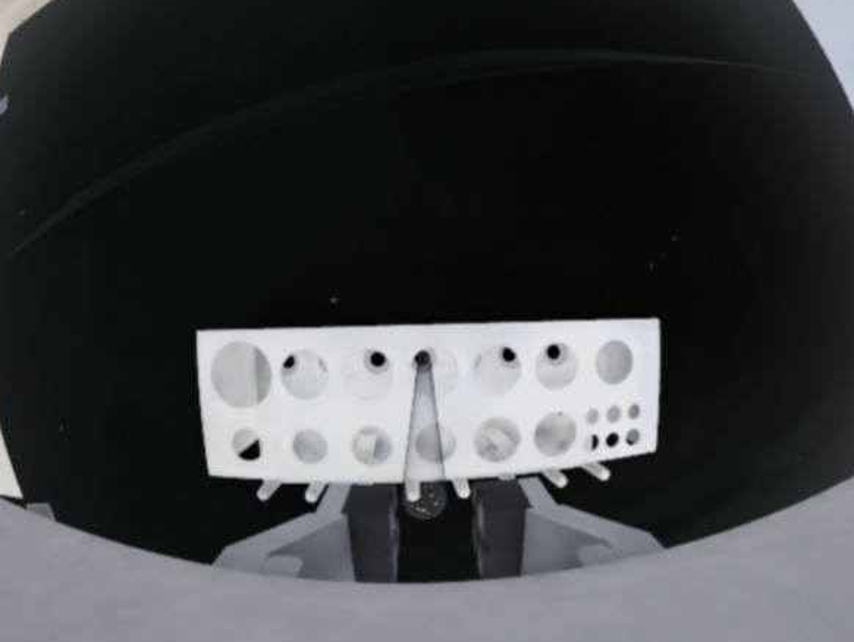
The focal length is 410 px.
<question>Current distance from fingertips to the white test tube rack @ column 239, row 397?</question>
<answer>My estimate: 169mm.</answer>
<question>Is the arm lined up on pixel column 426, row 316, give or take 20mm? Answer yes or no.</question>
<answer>No</answer>
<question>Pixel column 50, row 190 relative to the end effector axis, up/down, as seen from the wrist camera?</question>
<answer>That's 155mm up, gripper frame.</answer>
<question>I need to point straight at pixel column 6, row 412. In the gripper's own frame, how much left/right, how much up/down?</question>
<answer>The gripper should go 404mm to the left and 47mm down.</answer>
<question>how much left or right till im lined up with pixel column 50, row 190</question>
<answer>About 339mm to the left.</answer>
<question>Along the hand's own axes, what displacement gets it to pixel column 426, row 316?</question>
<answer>In the end effector's own frame, reaching pixel column 426, row 316 takes a move of 1mm to the left, 40mm up and 177mm forward.</answer>
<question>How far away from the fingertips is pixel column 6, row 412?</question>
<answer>Estimated at 432mm.</answer>
